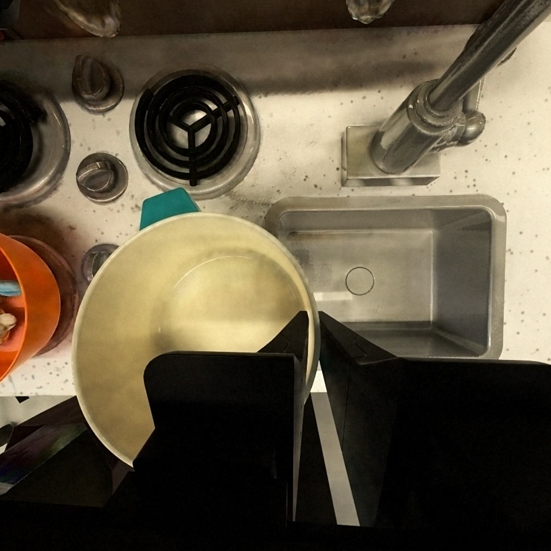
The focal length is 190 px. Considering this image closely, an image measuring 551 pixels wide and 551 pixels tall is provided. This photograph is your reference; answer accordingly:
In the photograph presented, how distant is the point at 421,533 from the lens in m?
0.030

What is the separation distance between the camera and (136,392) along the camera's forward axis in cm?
11.9

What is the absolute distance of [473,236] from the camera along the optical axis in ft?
0.685

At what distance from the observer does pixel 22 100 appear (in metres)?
0.197

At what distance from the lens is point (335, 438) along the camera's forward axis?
798mm

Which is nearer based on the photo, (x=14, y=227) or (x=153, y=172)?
(x=153, y=172)

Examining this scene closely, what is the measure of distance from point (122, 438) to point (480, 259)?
0.331 meters

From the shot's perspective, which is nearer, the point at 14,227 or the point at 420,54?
the point at 420,54

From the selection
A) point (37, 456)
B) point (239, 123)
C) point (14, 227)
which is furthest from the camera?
point (37, 456)

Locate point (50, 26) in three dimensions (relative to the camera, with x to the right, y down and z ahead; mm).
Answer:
(-224, -250, 202)

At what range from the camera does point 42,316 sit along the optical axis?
17.7 centimetres

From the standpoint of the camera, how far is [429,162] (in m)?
0.178

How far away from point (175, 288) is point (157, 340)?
40mm

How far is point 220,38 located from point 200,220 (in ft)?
0.764

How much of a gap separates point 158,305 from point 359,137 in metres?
0.234

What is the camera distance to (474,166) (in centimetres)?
19.2

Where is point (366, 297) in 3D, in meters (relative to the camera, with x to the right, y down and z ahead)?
(0.131, 0.031, 0.269)
